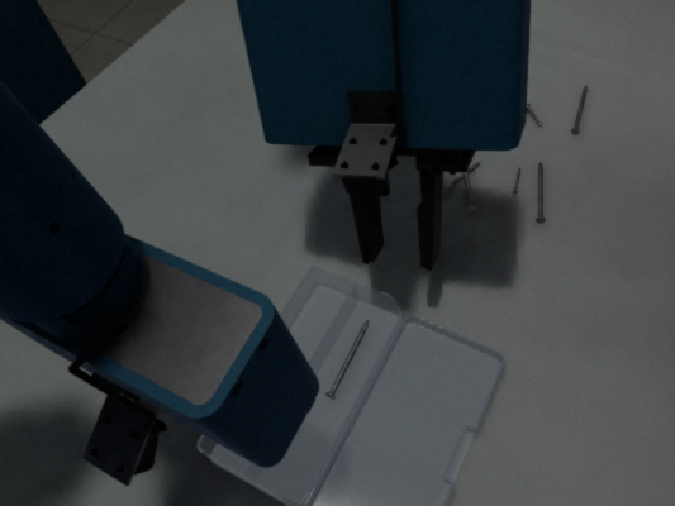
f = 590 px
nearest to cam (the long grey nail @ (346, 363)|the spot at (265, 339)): spot at (265, 339)
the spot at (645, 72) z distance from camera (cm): 49.2
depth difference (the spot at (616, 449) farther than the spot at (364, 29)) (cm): 5.1
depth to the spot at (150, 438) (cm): 27.4
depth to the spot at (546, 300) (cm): 38.8
